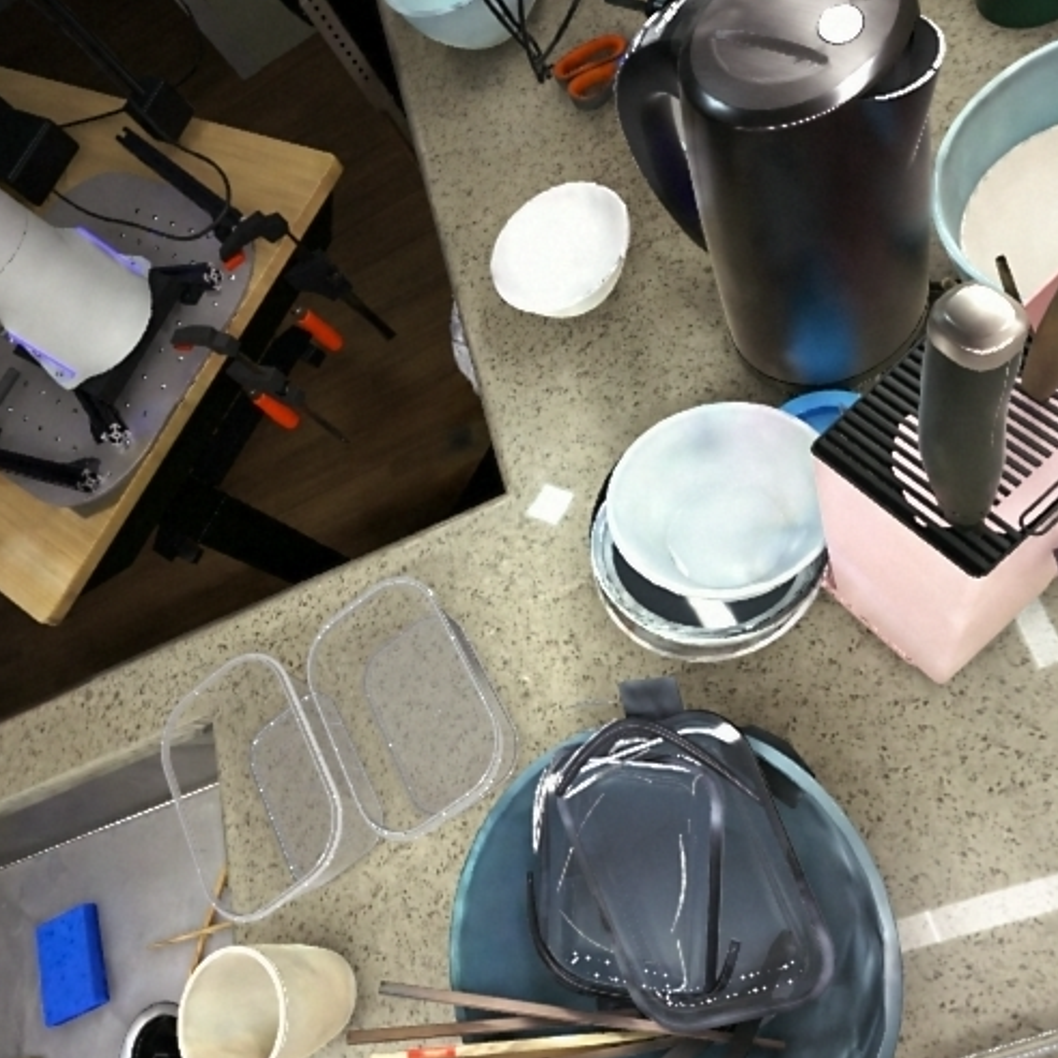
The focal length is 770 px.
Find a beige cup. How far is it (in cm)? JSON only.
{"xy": [241, 1031], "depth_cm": 57.0}
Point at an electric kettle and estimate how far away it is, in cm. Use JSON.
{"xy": [835, 278], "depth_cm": 48.0}
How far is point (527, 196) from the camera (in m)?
0.758
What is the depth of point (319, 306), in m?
2.080
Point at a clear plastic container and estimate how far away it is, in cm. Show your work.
Pixel: (450, 734)
Endpoints: (333, 744), (483, 665)
Size in the image = sqrt((483 - 333)^2 + (744 - 665)^2) = 170 px
True size ≈ 12.9 cm
Depth = focal length * true size / size in the image = 770 * 12.9 / 170 = 58.4 cm
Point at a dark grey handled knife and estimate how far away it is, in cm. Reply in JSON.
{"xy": [973, 413], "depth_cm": 22.5}
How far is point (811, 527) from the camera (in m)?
0.505
